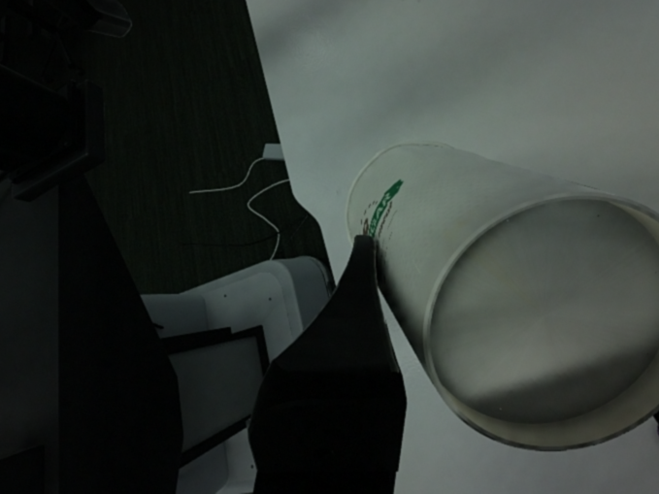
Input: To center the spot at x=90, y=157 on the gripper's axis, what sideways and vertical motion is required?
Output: Aligning the claw with the spot at x=90, y=157 in gripper coordinates takes 11.1 inches to the left and 1.5 inches down.
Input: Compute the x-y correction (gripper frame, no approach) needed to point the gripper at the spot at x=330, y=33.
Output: The sideways and vertical offset from the gripper's axis to the spot at x=330, y=33 is 2.1 inches to the left and 2.6 inches up.
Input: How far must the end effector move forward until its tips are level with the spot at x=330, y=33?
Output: In the gripper's forward direction, the gap from the tips to the spot at x=330, y=33 measures 15.7 inches.
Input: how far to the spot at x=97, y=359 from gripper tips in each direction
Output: To touch the spot at x=97, y=359, the robot must shift its gripper 11.2 inches to the left, 8.6 inches down and 4.7 inches forward.
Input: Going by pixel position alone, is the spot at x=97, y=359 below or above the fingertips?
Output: The spot at x=97, y=359 appears below the fingertips in the picture.
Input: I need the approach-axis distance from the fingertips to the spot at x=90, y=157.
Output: The approach depth from the fingertips to the spot at x=90, y=157 is about 8.2 inches.
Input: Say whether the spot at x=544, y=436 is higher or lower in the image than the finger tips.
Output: In the image, the spot at x=544, y=436 appears lower than the finger tips.
